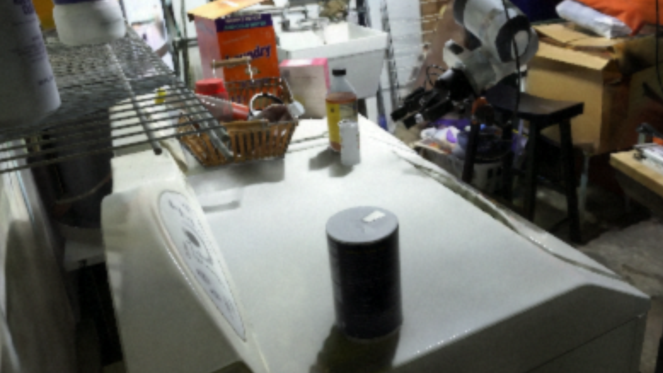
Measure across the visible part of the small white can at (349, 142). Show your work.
Physical size ~ 9.6 cm
Edges: (347, 119), (352, 164)
Size in the image = sqrt((352 - 347)**2 + (164 - 119)**2) = 45 px
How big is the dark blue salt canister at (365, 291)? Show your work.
Physical size ~ 16.0 cm
Edges: (360, 206), (369, 343)
Size in the image = sqrt((369 - 360)**2 + (343 - 206)**2) = 137 px
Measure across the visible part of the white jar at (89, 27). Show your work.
Physical size ~ 6.5 cm
Edges: (86, 1), (92, 44)
Size in the image = sqrt((92 - 86)**2 + (44 - 1)**2) = 43 px
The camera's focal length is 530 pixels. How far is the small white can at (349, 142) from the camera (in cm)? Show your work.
Depth = focal length * physical size / size in the image = 530 * 9.6 / 45 = 113.1 cm
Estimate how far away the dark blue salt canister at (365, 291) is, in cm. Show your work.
Depth = focal length * physical size / size in the image = 530 * 16.0 / 137 = 61.9 cm
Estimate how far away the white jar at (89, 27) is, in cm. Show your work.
Depth = focal length * physical size / size in the image = 530 * 6.5 / 43 = 80.1 cm
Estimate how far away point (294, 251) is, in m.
0.82
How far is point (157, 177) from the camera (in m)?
0.92
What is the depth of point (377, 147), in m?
1.20
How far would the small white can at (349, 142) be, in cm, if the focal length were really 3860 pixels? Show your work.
Depth = focal length * physical size / size in the image = 3860 * 9.6 / 45 = 823.5 cm
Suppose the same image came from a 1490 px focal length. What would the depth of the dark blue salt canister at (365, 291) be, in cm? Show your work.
Depth = focal length * physical size / size in the image = 1490 * 16.0 / 137 = 174.0 cm
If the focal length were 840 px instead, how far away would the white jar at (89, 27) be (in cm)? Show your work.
Depth = focal length * physical size / size in the image = 840 * 6.5 / 43 = 127.0 cm
